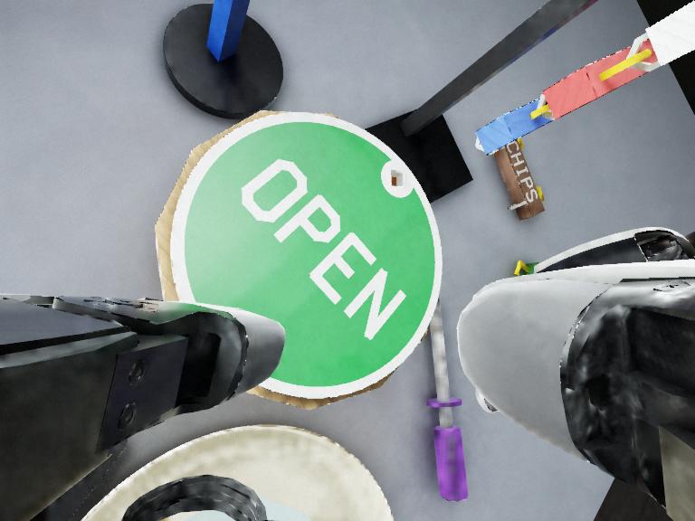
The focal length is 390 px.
The spot at pixel (x=355, y=291) appears at a camera distance of 19 centimetres.
The distance from the camera to the sign at pixel (x=278, y=228) is 18 centimetres.
The distance from the sign at pixel (x=278, y=228) to the brown slat at pixel (x=511, y=157) is 26 centimetres.
